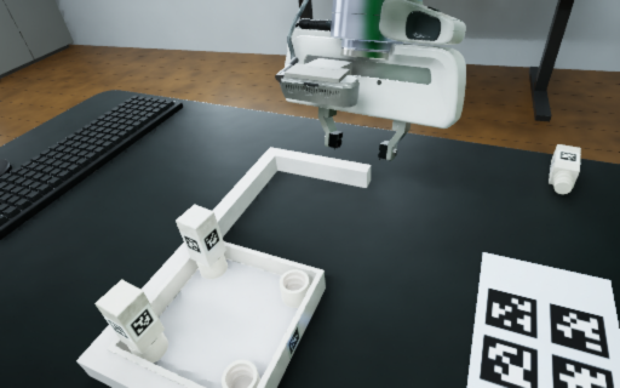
- the white rectangular block at x=200, y=233 vs the keyboard at x=75, y=164, which is further away
Answer in JSON.
- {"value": "keyboard"}
- What depth would a depth sensor at the camera report for pixel x=334, y=361? [cm] Answer in JSON.
- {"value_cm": 38.8}
- Depth reading at pixel x=145, y=100? [cm] Answer in JSON.
- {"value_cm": 85.2}
- dist the white square tray at x=230, y=304 to the keyboard at x=75, y=164? [cm] Answer in JSON.
- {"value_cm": 43.4}
- Tell which is farther away: pixel x=431, y=357 or the white square tray at x=230, y=304. Answer in JSON.
- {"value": "white square tray at x=230, y=304"}
